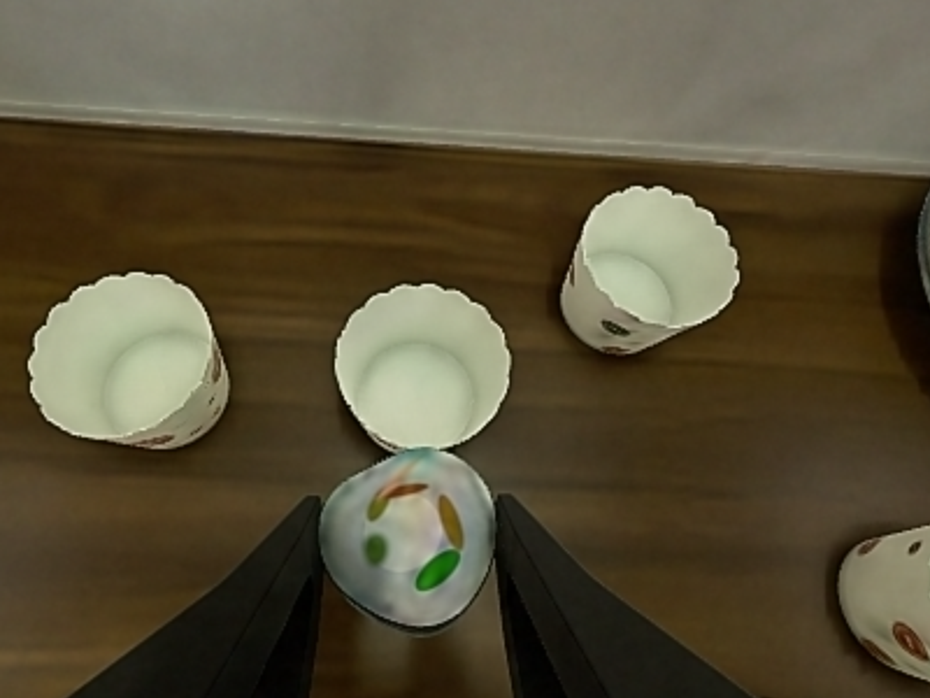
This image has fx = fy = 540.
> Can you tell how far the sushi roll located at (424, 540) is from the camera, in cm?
10.4
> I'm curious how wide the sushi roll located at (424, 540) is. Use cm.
3.7
